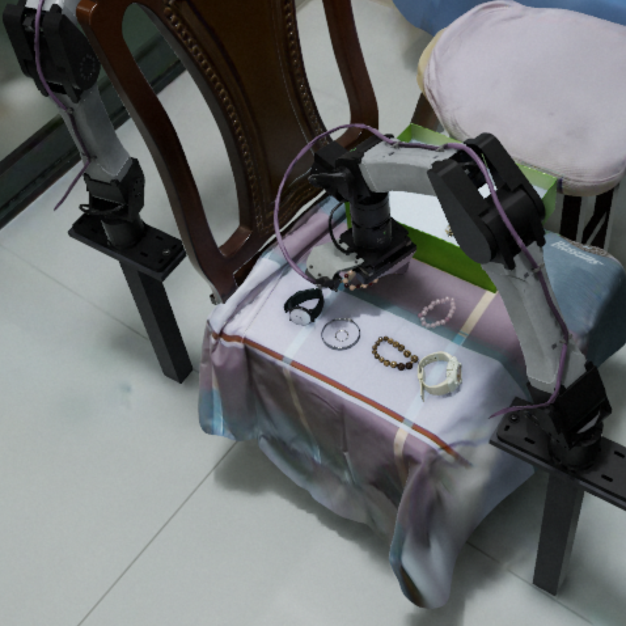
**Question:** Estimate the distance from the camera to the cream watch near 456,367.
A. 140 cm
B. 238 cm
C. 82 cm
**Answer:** A. 140 cm

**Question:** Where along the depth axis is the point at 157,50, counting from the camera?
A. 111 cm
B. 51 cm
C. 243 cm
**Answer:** C. 243 cm

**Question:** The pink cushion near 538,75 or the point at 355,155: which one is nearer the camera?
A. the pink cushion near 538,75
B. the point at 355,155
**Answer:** B. the point at 355,155

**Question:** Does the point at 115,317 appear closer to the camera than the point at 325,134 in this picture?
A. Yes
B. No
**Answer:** B. No

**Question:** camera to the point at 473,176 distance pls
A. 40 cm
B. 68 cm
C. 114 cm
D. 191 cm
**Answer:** C. 114 cm

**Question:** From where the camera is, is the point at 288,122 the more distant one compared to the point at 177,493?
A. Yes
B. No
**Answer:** B. No

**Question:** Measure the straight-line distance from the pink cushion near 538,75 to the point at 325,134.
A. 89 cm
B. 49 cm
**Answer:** B. 49 cm

